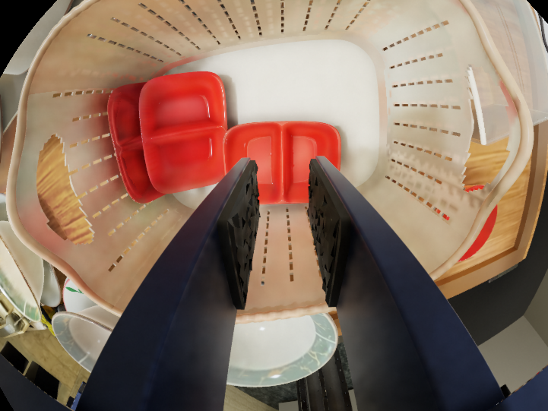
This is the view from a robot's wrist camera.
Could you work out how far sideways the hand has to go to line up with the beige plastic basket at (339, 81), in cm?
right by 4
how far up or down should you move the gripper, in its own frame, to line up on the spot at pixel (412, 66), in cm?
up by 7
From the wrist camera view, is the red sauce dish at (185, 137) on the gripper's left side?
Yes
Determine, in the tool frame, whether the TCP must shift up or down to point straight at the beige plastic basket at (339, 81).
up
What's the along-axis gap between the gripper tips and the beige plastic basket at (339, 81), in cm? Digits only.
10
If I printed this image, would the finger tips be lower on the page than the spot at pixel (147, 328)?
No
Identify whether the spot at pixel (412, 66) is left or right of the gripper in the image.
right
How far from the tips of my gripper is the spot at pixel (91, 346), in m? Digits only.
0.33
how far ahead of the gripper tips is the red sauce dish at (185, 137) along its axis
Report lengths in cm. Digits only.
8
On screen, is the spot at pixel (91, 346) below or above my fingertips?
Below
